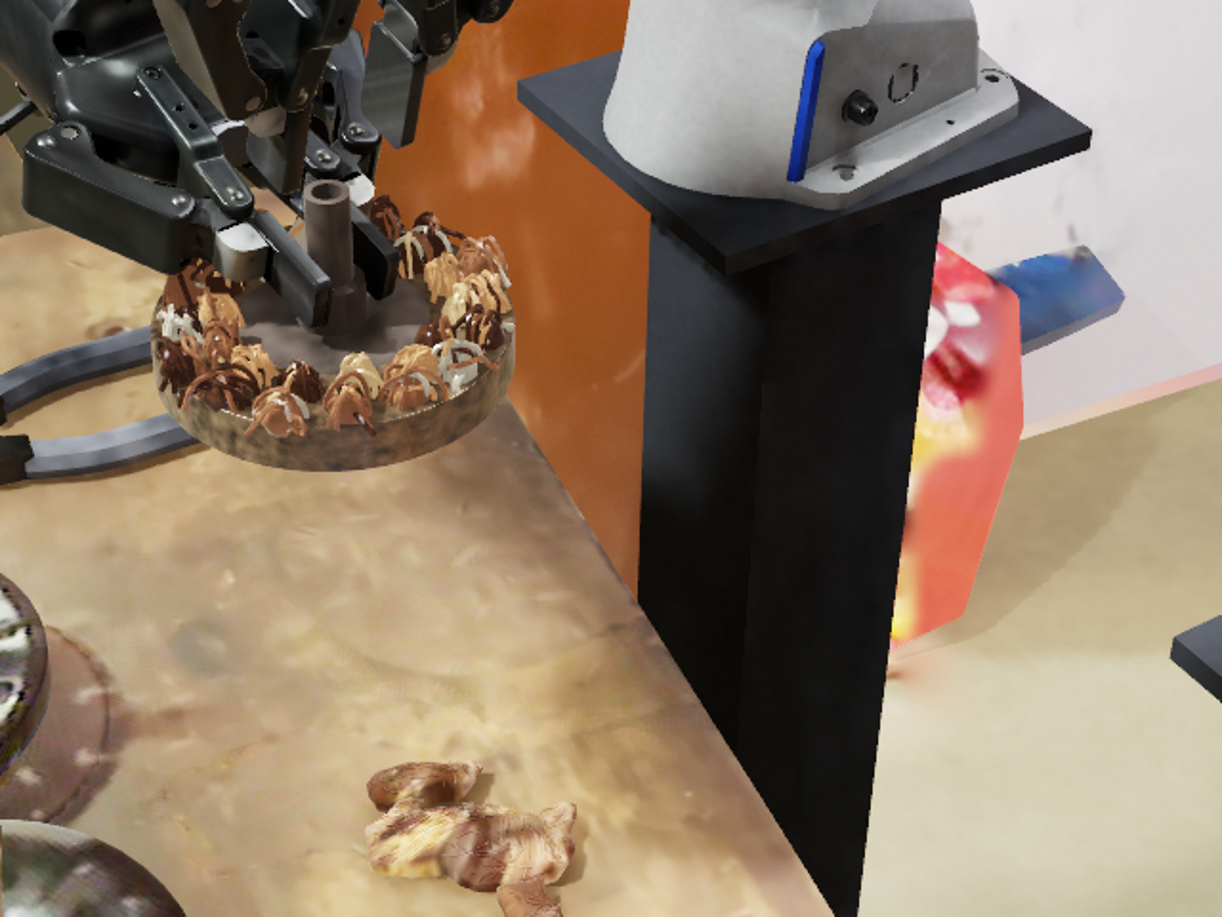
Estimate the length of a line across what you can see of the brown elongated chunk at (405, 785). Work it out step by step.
Physical size ≈ 4.2 cm
Opposite edges: (366, 790), (479, 777)
Size in pixels = √((479 - 366)² + (790 - 777)²) = 114 px
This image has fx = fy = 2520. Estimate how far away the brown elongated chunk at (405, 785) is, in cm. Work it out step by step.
Depth = focal length × physical size / size in pixels = 2520 × 4.2 / 114 = 92.8 cm
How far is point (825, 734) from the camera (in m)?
1.581
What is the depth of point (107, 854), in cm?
86.2
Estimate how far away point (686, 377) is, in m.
1.438
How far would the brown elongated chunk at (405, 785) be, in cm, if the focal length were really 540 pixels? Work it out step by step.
Depth = focal length × physical size / size in pixels = 540 × 4.2 / 114 = 19.9 cm
